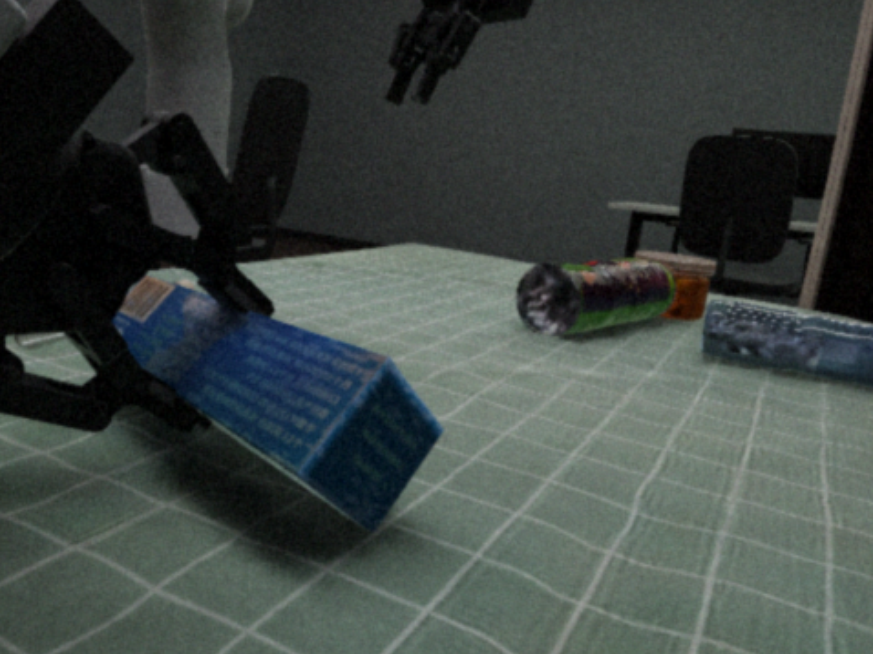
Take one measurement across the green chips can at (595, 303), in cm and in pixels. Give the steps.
Actual size ≈ 6.6 cm
Edges: (592, 261), (597, 328)
Size in pixels = sqrt((597 - 592)^2 + (328 - 261)^2) = 67 px
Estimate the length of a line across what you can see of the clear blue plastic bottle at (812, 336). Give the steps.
Actual size ≈ 5.0 cm
Edges: (806, 374), (817, 314)
Size in pixels = sqrt((817 - 806)^2 + (374 - 314)^2) = 61 px
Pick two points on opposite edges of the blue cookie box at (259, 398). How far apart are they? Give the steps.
Actual size ≈ 5.1 cm
Edges: (233, 438), (307, 330)
Size in pixels = sqrt((307 - 233)^2 + (438 - 330)^2) = 131 px
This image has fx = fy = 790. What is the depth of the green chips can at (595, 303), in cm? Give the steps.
Distance from the camera = focal length * actual size / size in pixels = 790 * 6.6 / 67 = 77.8 cm
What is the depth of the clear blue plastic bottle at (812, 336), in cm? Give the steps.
Distance from the camera = focal length * actual size / size in pixels = 790 * 5.0 / 61 = 64.8 cm
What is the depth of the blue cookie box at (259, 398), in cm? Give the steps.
Distance from the camera = focal length * actual size / size in pixels = 790 * 5.1 / 131 = 30.8 cm
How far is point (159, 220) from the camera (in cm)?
101.5
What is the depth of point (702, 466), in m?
0.421
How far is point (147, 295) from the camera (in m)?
0.409
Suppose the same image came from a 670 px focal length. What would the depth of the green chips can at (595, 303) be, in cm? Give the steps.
Distance from the camera = focal length * actual size / size in pixels = 670 * 6.6 / 67 = 66.0 cm
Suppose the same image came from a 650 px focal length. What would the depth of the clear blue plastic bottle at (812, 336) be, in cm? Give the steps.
Distance from the camera = focal length * actual size / size in pixels = 650 * 5.0 / 61 = 53.3 cm
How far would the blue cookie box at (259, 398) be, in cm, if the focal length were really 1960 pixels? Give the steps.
Distance from the camera = focal length * actual size / size in pixels = 1960 * 5.1 / 131 = 76.3 cm
